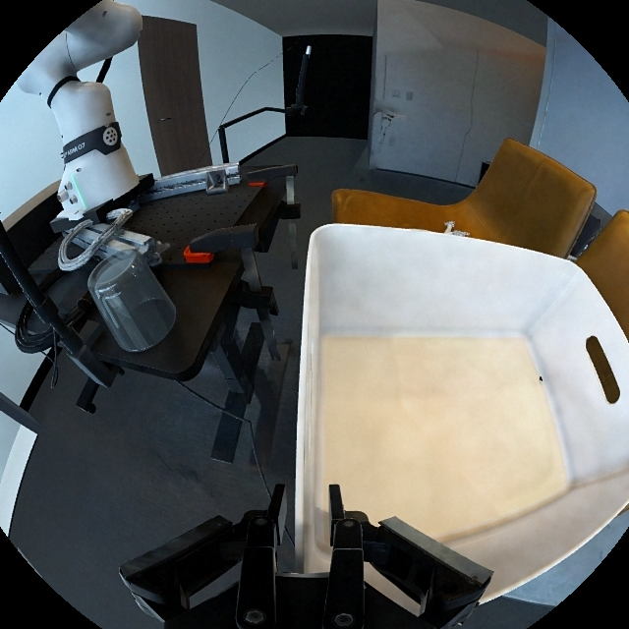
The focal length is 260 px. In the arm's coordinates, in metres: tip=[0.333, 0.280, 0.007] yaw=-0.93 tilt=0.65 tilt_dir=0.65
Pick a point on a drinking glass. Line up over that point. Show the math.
Drinking glass: pixel (132, 312)
Where the gripper would land: (309, 500)
Gap right in the image ≈ -0.154 m
Gap up in the image ≈ 0.123 m
Image right, in the arm's axes = (cos(yaw), sin(yaw)) = (cos(-0.93), sin(-0.93)) = (0.598, -0.802)
Image up, in the arm's axes = (-sin(yaw), cos(yaw)) = (0.802, 0.598)
Move = gap right × image right + gap up × image up = -0.154 × (0.598, -0.802) + 0.123 × (0.802, 0.598) = (0.007, 0.197) m
New position = tip + move = (0.333, 0.280) + (0.007, 0.197) = (0.340, 0.477) m
Distance to move = √(0.007² + 0.197²) = 0.197 m
Lined up before moving (within 0.02 m)? 0.197 ≥ 0.02, so no
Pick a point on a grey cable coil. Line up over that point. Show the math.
Grey cable coil: pixel (67, 264)
Where the gripper would land: (309, 500)
Gap right in the image ≈ -0.351 m
Gap up in the image ≈ 0.214 m
Image right, in the arm's axes = (cos(yaw), sin(yaw)) = (cos(-0.93), sin(-0.93)) = (0.598, -0.802)
Image up, in the arm's axes = (-sin(yaw), cos(yaw)) = (0.802, 0.598)
Move = gap right × image right + gap up × image up = -0.351 × (0.598, -0.802) + 0.214 × (0.802, 0.598) = (-0.038, 0.409) m
New position = tip + move = (0.333, 0.280) + (-0.038, 0.409) = (0.295, 0.689) m
Distance to move = √((-0.038)² + 0.409²) = 0.411 m
Lined up before moving (within 0.02 m)? 0.411 ≥ 0.02, so no
